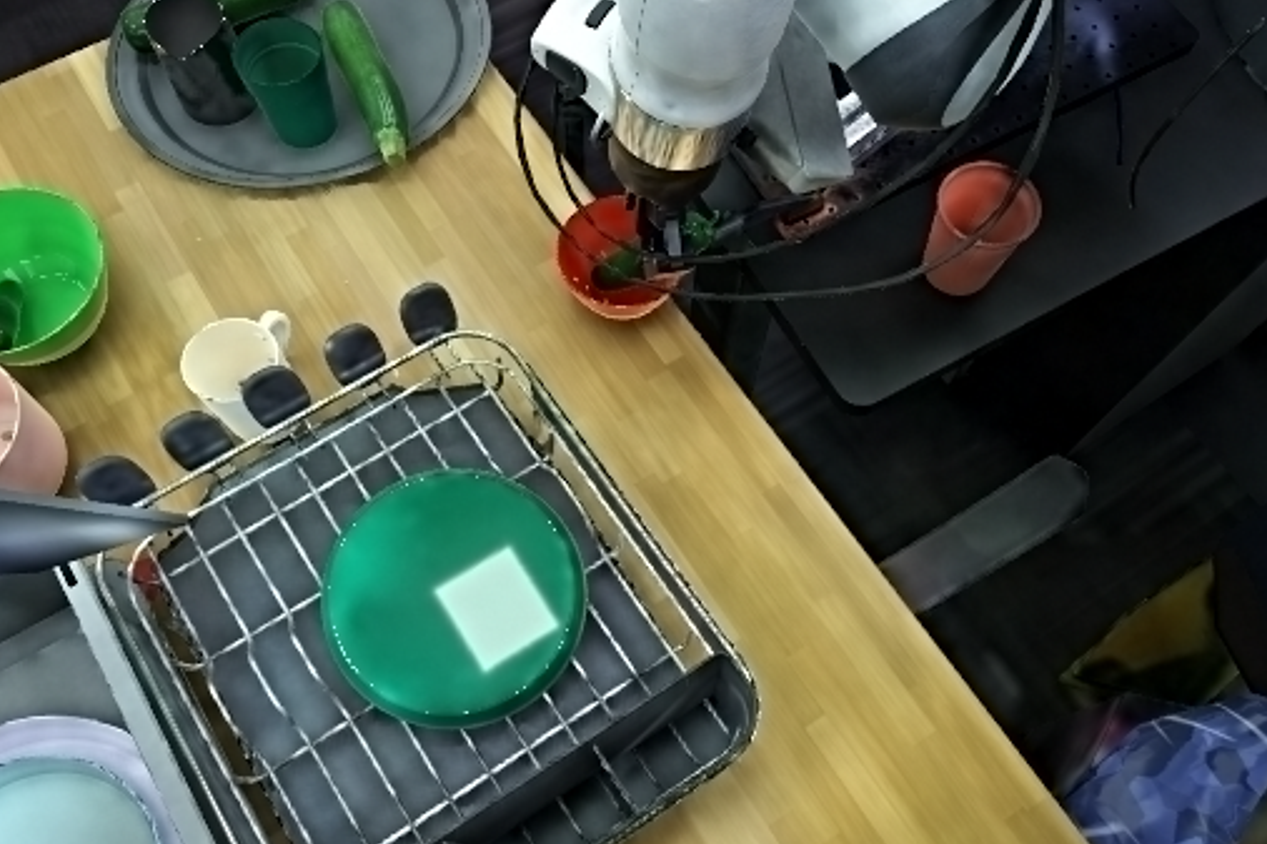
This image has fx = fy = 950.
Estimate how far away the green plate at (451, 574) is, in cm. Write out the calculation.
Actual size ≈ 17.9 cm
Opposite edges: (321, 598), (587, 598)
Size in pixels = 587 - 321 = 266 px
Depth = focal length × actual size / size in pixels = 950 × 17.9 / 266 = 63.9 cm
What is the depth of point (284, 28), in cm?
82.5
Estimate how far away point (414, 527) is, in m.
0.654
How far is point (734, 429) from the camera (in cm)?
79.0
